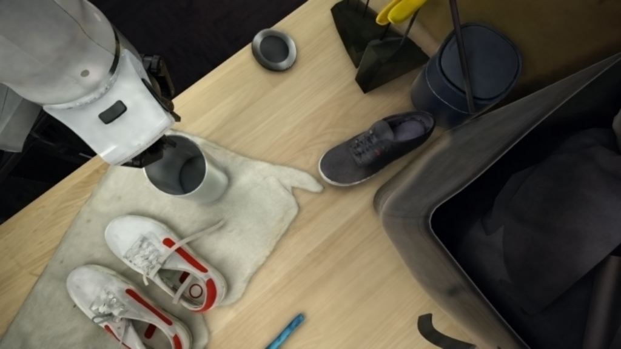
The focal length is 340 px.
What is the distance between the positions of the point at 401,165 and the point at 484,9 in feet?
0.965

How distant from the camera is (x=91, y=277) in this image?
0.570 meters

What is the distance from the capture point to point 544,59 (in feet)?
1.742

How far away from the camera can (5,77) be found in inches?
8.22

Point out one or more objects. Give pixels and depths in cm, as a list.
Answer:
- white red shoe [189,281]: 55.5 cm
- dark grey shoe [387,139]: 59.5 cm
- dark blue container [449,116]: 61.2 cm

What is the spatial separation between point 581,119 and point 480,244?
26.8cm

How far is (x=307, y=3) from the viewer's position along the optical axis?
71.1 centimetres

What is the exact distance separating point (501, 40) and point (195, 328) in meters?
0.714

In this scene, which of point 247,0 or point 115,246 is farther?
point 247,0

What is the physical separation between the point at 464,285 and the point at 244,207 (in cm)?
40.5

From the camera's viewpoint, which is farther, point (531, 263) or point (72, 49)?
point (531, 263)

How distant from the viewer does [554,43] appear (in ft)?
1.641

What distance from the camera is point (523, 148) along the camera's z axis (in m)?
0.472

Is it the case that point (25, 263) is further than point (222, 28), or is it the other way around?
point (222, 28)

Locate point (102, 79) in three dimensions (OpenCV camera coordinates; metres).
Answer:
(-0.158, -0.072, 0.257)

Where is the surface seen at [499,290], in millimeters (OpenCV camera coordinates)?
(202, 124, 361)

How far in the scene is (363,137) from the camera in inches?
23.80

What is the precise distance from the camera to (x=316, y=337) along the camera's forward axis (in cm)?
60.3
